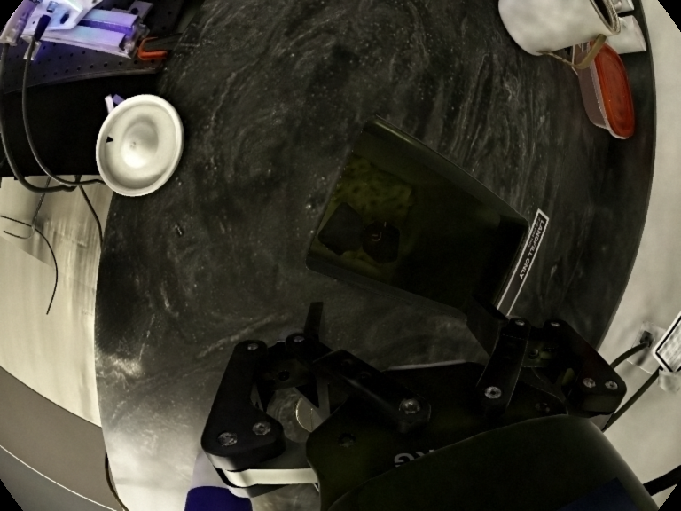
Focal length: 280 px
how far is the white round lid near (141, 161) off the gripper centerline, left or right? I need it in cm.
=> 19.3 centimeters to the left
Right or left: which way to slide the gripper toward the white mug near (550, 16)?
=> Right
My fingers vs the point at (197, 141): how far apart, left to right? I need it in cm.
=> 14.8 centimeters to the left
To grab the point at (341, 166), do I steer left or right?
=> Left
Compute the displacement from the fingertips to the point at (414, 9) in the end-effector frame. I need it in cm.
=> 3.7 centimeters to the right, then 25.6 centimeters up, then 10.1 centimeters forward
